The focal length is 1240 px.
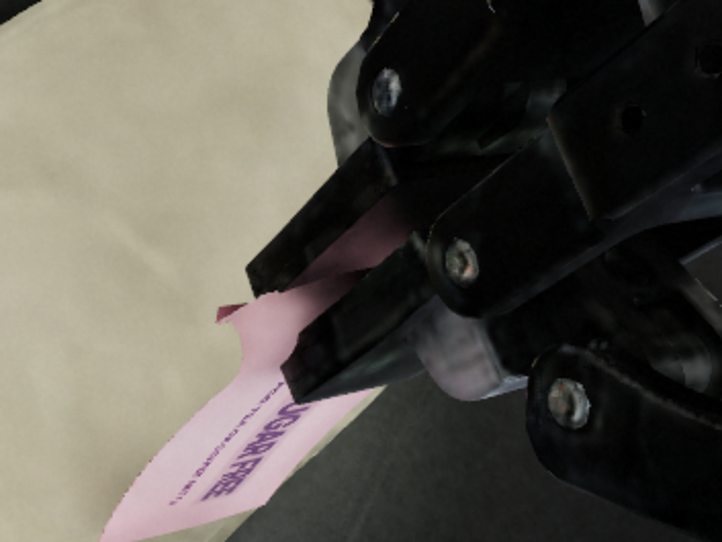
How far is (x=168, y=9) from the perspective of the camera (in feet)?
0.912

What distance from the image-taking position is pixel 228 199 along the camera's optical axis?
0.869ft

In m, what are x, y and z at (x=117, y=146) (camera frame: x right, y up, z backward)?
(-0.051, 0.026, -0.256)

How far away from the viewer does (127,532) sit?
8.29 inches

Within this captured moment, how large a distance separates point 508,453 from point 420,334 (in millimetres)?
144

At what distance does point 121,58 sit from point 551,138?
0.169 m

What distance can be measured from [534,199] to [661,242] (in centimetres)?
2.4

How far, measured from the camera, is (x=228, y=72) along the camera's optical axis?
0.280 meters

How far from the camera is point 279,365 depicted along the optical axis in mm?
163

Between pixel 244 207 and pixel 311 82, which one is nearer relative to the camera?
pixel 244 207

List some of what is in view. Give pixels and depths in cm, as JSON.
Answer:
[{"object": "pink sugar-free packet", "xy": [207, 467], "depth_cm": 19.8}]

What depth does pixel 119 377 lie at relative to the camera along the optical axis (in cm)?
23.4

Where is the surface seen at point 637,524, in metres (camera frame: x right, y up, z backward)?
(0.064, -0.059, -0.293)

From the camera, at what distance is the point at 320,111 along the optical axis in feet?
0.947

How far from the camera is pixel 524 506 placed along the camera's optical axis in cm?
27.9
